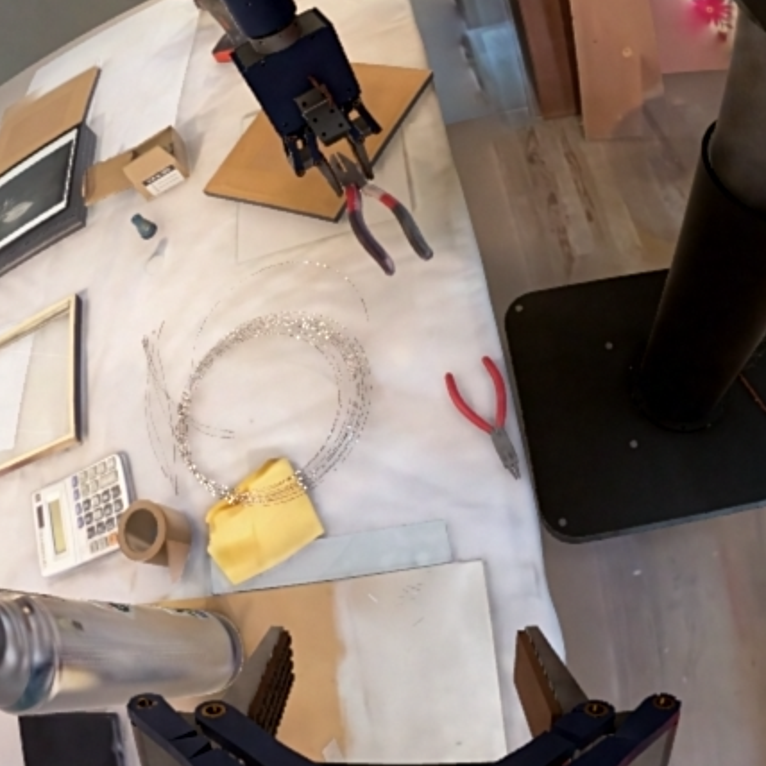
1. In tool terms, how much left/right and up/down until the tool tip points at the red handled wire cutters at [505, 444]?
right by 3.6 inches, up by 0.9 inches
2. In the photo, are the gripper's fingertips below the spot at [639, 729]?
no
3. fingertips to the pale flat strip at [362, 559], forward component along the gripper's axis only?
approximately 12.9 inches
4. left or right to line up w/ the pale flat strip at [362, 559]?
left
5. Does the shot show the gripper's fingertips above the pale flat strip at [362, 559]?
no
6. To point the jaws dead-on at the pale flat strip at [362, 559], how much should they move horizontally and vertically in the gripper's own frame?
left by 1.5 inches, down by 3.2 inches
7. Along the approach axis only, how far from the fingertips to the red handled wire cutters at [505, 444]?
approximately 13.3 inches
